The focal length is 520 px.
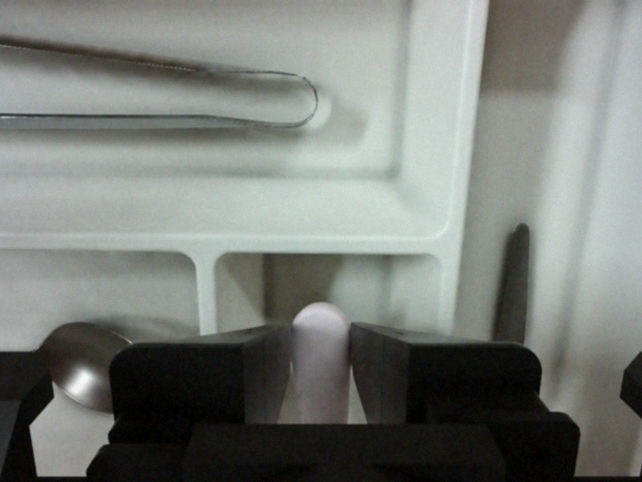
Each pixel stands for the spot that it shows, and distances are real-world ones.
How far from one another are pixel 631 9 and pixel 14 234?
8.98 inches

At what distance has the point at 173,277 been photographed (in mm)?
226

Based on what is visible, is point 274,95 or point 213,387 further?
point 274,95

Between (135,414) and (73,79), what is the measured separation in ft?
0.47

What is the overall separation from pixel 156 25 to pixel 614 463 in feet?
0.81

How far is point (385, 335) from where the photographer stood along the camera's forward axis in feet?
0.44

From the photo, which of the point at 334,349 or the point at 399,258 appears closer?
the point at 334,349

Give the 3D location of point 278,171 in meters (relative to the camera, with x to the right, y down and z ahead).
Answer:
(-0.017, -0.028, 0.212)

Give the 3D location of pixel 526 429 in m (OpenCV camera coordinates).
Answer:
(0.037, 0.034, 0.096)

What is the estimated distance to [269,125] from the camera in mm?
185

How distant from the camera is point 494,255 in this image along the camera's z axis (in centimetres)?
22.4

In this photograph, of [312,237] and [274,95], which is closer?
[312,237]

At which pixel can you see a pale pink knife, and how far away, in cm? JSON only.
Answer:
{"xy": [317, 376], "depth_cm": 18.1}

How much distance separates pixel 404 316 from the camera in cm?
21.2

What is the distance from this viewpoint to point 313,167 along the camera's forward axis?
21.2 centimetres

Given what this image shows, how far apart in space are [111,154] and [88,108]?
0.02 m

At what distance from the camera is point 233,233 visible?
172 millimetres

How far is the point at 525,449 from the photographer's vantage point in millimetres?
97
